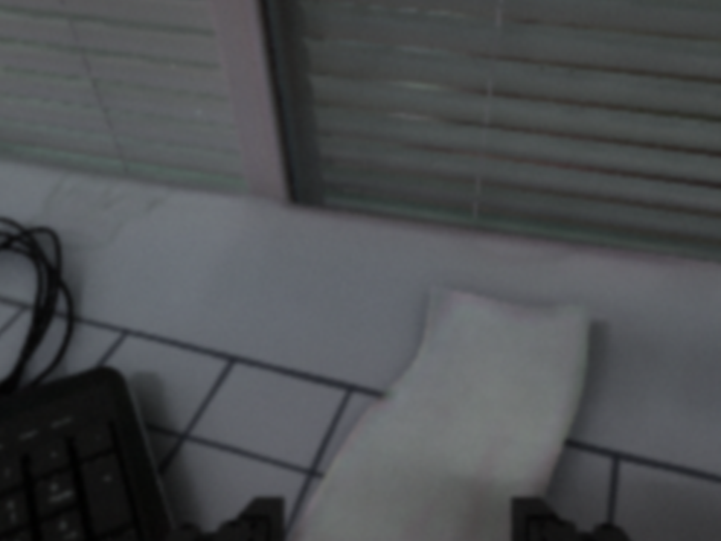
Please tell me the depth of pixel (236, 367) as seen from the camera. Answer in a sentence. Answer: The distance between the camera and pixel (236, 367) comes out to 34.5 centimetres.
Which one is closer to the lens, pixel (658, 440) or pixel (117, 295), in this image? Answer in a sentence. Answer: Comparing pixel (658, 440) and pixel (117, 295), the smaller distance from the camera belongs to pixel (658, 440).
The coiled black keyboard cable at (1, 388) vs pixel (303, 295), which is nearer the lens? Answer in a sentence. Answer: Comparing the coiled black keyboard cable at (1, 388) and pixel (303, 295), the smaller distance from the camera belongs to the coiled black keyboard cable at (1, 388).
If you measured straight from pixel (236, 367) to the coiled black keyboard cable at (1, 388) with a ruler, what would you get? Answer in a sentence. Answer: Pixel (236, 367) and the coiled black keyboard cable at (1, 388) sit about 11.7 centimetres from each other.
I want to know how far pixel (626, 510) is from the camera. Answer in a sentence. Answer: Measured from the camera, pixel (626, 510) is 27.4 centimetres away.
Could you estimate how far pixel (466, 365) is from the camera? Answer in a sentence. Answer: The depth of pixel (466, 365) is 32.6 centimetres.
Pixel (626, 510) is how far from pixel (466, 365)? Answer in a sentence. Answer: The distance separating pixel (466, 365) and pixel (626, 510) is roughly 10.4 centimetres.
